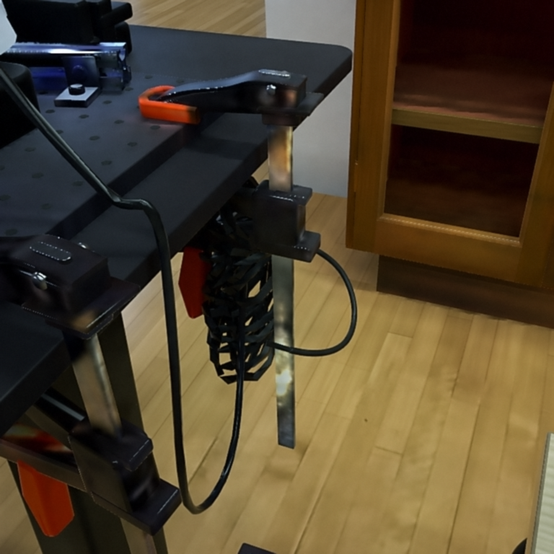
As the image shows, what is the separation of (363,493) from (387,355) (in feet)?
1.239

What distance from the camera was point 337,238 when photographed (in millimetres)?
1915

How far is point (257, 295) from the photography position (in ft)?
1.602

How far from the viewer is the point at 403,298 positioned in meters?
1.680

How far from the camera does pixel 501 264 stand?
1.489 meters

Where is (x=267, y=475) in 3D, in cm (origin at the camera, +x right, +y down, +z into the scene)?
(-1.7, 36.5, 124.8)

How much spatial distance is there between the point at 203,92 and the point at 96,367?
0.652ft

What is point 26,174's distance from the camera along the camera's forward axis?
358mm

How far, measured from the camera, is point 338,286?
172.8cm

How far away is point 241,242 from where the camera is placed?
0.448 meters

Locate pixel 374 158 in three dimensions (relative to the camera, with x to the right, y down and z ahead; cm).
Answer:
(20.9, -25.6, 146.6)

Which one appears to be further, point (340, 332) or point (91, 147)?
point (340, 332)

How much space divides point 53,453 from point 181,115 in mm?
203

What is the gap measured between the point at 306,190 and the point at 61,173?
5.77 inches

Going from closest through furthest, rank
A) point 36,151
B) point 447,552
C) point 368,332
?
point 36,151
point 447,552
point 368,332

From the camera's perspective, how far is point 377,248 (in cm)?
159.1

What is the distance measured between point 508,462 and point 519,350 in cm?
32.7

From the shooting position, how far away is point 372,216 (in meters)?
1.548

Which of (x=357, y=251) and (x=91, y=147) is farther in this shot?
(x=357, y=251)

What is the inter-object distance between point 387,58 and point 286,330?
0.984 meters

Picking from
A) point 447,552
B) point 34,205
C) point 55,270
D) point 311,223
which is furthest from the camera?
point 311,223

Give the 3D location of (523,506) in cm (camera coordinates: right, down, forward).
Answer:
(42.9, 40.0, 118.3)

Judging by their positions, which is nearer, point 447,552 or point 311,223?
point 447,552
